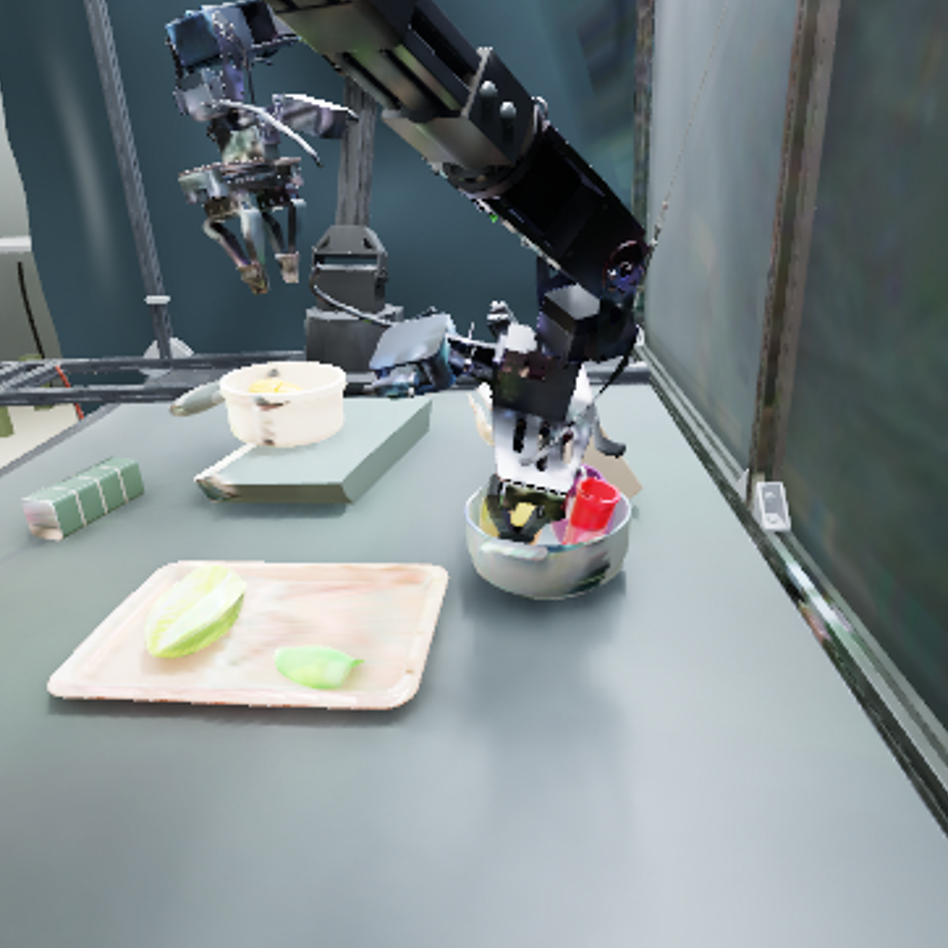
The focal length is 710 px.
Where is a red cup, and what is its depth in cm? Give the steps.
Position in the image: (585, 527)
Edges: (585, 542), (601, 479)
Size in the image = sqrt((601 - 585)^2 + (542 - 479)^2) = 65 px
Physical size: about 4.3 cm
Distance from the camera = focal length * physical size / size in the image = 710 * 4.3 / 65 = 47.0 cm
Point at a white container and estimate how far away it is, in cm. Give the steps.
Position in the image: (247, 422)
Edges: (170, 404), (343, 404)
Size in the image = 343 - 170 = 173 px
Physical size: about 17.1 cm
Distance from the camera = focal length * physical size / size in the image = 710 * 17.1 / 173 = 70.2 cm
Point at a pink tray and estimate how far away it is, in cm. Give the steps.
Position in the image: (281, 606)
Edges: (99, 627), (431, 637)
Size in the image = sqrt((431 - 99)^2 + (637 - 627)^2) = 332 px
Physical size: about 22.1 cm
Distance from the camera = focal length * physical size / size in the image = 710 * 22.1 / 332 = 47.3 cm
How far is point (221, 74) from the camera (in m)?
0.627
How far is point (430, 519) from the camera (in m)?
0.618
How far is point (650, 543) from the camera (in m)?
0.564
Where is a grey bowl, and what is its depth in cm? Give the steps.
Position in the image: (543, 574)
Edges: (466, 540), (628, 550)
Size in the image = sqrt((628 - 466)^2 + (550 - 540)^2) = 162 px
Physical size: about 11.1 cm
Distance from the camera = focal length * physical size / size in the image = 710 * 11.1 / 162 = 48.6 cm
